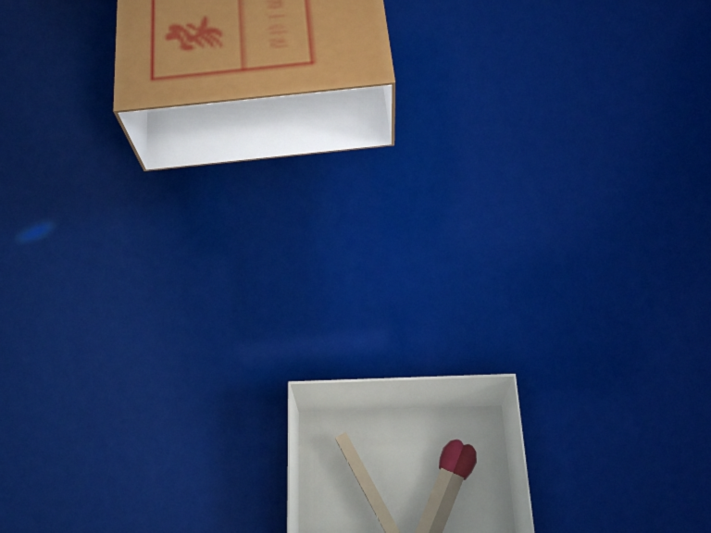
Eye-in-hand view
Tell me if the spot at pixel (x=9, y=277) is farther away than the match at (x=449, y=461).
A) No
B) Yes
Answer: B
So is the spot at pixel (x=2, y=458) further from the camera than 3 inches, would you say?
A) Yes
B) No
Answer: A
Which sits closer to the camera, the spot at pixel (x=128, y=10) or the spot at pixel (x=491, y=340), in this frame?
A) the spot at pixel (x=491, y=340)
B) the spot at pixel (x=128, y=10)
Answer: B
